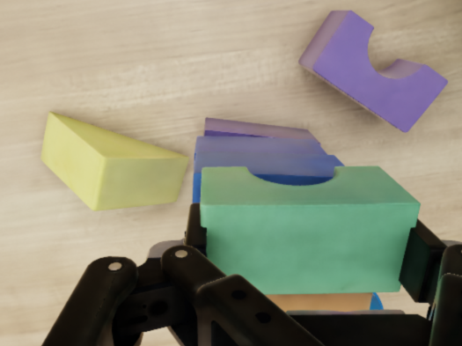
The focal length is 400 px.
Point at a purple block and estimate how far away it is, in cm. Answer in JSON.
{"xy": [254, 128], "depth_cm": 26.8}
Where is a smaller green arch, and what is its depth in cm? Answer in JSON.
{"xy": [324, 248], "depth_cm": 14.2}
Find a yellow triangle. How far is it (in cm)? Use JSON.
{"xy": [121, 179], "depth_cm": 25.8}
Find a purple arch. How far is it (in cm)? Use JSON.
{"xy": [340, 37], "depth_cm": 22.9}
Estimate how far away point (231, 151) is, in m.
0.216
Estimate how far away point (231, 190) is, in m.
0.146
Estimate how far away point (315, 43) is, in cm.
25.2
